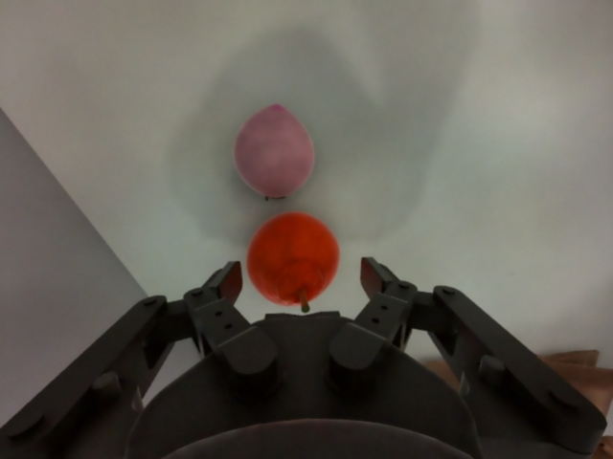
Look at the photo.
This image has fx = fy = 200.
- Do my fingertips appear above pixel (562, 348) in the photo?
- yes
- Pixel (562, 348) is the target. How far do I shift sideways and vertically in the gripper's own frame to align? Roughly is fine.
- 33 centimetres to the right, 15 centimetres down
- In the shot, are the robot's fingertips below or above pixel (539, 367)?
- above
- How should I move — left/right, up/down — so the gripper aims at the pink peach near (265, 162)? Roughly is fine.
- 2 centimetres to the left, 8 centimetres up
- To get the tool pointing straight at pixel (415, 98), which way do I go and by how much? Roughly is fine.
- 11 centimetres to the right, 14 centimetres up
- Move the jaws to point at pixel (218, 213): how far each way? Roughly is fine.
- 8 centimetres to the left, 3 centimetres up
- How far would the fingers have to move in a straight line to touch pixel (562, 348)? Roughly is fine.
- 37 centimetres
